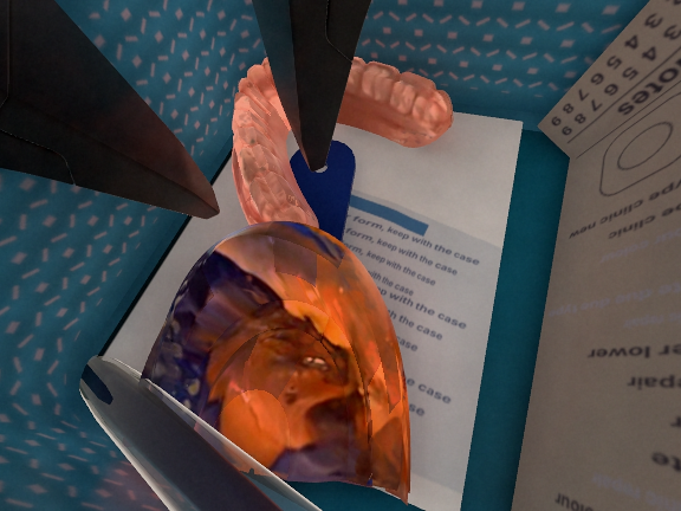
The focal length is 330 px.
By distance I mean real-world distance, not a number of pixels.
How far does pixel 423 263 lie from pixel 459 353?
25mm

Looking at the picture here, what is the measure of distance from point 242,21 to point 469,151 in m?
0.089

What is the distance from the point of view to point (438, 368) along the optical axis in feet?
0.260

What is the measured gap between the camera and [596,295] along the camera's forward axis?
7.0 centimetres

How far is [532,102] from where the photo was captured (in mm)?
105

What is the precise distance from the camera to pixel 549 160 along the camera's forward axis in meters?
0.102

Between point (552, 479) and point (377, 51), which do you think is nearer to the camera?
point (552, 479)

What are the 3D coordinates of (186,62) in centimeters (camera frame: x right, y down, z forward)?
(-4.8, -6.0, 10.0)

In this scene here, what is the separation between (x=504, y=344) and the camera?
82mm

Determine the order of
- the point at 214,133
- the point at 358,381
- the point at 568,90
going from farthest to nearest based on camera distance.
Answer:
1. the point at 214,133
2. the point at 568,90
3. the point at 358,381

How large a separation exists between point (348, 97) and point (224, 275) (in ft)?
0.240

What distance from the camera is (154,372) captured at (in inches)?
3.01

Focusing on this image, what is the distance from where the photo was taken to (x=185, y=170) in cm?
7.5

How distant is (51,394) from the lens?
0.265ft

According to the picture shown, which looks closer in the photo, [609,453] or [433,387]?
[609,453]

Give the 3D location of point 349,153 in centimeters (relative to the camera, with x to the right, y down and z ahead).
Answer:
(0.3, -3.4, 10.9)

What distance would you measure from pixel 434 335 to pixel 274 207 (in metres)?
0.052
